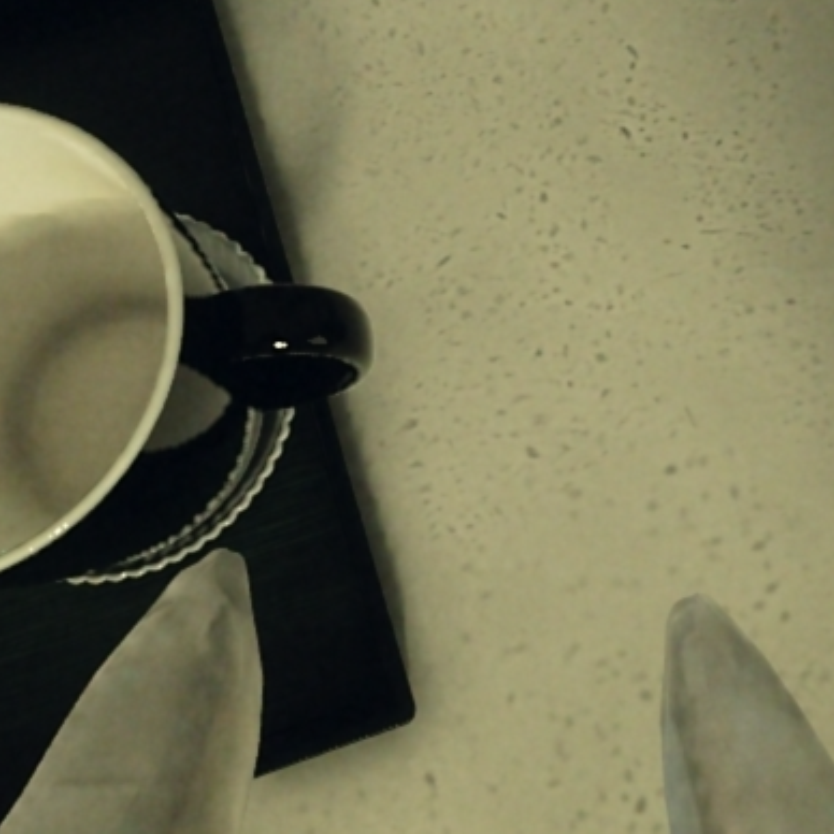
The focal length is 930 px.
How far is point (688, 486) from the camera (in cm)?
26.0
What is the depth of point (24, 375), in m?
0.253
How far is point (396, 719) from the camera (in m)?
0.227
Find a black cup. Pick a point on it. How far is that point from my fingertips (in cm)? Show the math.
Where the fingertips would meet: pixel (463, 606), depth ≈ 9.4 cm
Black cup: pixel (52, 336), depth ≈ 25.6 cm
Ahead = object depth - fingertip depth = 25.6 - 9.4 = 16.2 cm
Right of the fingertips ≈ -12.0 cm
Down from the fingertips ≈ -2.4 cm
Straight-line distance = √(ahead² + right² + down²) = √(16.2² + (-12.0)² + (-2.4)²) = 20.3 cm
